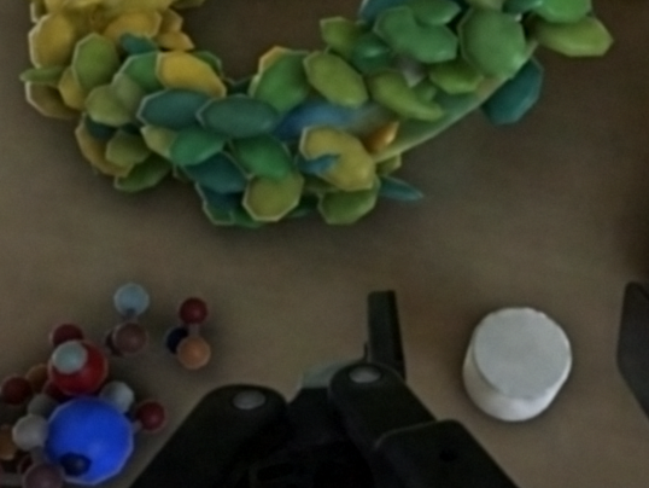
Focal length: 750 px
- measured depth of the small white bottle cap at x=503, y=369 (cm): 19.2
- distance between the yellow green ring at x=385, y=96 and the small white bottle cap at x=503, y=369 (cm): 7.6
- gripper opening for the small white bottle cap at x=503, y=369 (cm): 2.5
- the molecule model at x=60, y=420 camera depth (cm): 18.5
